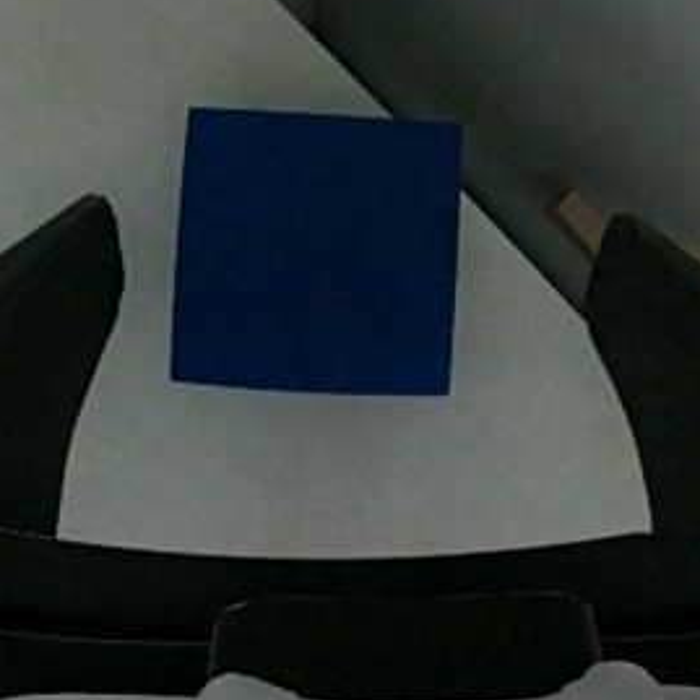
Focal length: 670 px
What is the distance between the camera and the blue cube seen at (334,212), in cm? I'd estimate 11.5 cm.
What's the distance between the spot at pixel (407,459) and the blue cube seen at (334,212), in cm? approx 8.2 cm
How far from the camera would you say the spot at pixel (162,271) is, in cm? About 16.4 cm from the camera.
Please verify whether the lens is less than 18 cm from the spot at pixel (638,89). no
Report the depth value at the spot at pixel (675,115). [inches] Looks like 13.1 in.
